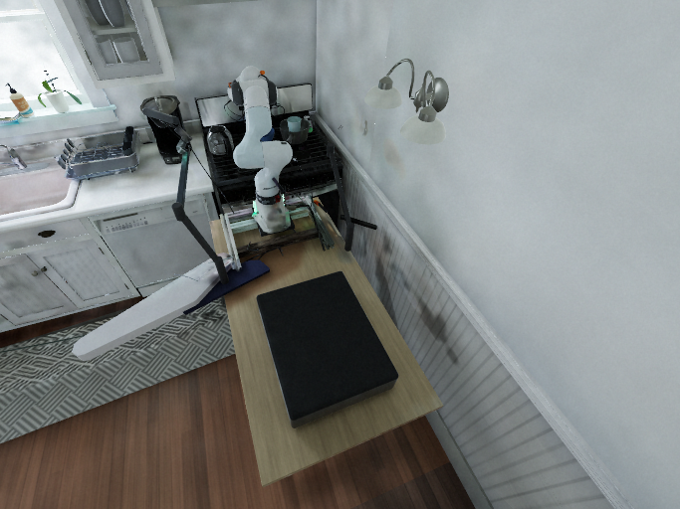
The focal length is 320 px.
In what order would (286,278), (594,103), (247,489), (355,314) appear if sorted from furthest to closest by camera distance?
1. (247,489)
2. (286,278)
3. (355,314)
4. (594,103)

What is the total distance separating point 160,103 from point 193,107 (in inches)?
12.82

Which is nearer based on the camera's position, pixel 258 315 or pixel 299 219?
pixel 258 315

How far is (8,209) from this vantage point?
5.516ft

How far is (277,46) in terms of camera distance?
185.6 cm

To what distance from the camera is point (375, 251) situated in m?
1.948

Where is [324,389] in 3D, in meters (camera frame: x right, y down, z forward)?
(-0.062, 0.399, 0.993)

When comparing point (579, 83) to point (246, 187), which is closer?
point (579, 83)

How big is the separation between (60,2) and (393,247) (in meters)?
1.849

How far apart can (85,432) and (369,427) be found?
1653mm

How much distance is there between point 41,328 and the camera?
1.986 metres

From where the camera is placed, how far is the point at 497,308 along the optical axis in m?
1.162

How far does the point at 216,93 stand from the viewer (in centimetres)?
190.8

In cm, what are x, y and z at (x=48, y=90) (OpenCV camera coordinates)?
(-161.8, -90.9, 151.1)

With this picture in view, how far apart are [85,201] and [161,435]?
1.322 metres

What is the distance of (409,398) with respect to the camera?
3.653 feet

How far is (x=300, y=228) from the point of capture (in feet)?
5.217
